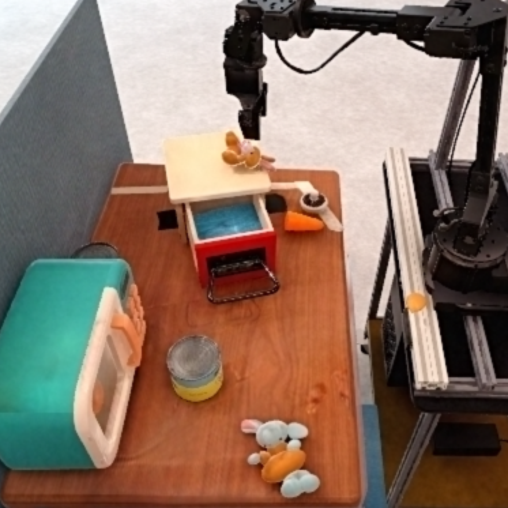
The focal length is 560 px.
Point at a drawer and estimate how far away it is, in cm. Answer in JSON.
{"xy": [245, 258], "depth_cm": 80.5}
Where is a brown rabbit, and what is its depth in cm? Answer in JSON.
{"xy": [237, 154], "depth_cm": 84.7}
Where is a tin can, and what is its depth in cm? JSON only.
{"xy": [192, 372], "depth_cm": 67.3}
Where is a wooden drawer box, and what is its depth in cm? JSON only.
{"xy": [191, 180], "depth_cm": 83.6}
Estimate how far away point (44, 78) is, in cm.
70.6
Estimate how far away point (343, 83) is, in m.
2.500
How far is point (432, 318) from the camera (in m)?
0.783
